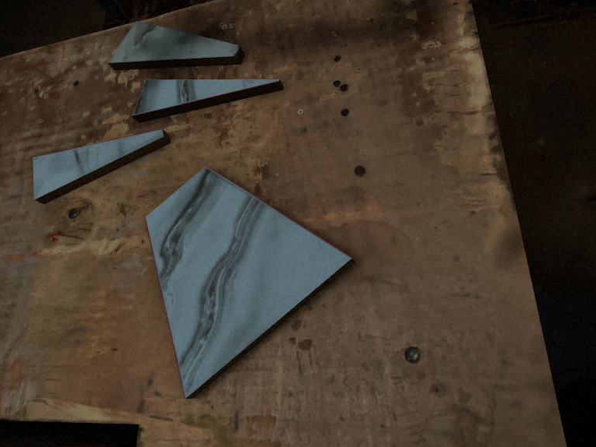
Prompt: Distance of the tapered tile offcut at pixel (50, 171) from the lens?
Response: 22.7 inches

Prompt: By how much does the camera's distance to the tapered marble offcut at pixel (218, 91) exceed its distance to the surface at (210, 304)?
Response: 4.0 inches

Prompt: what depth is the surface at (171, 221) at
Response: 19.1 inches

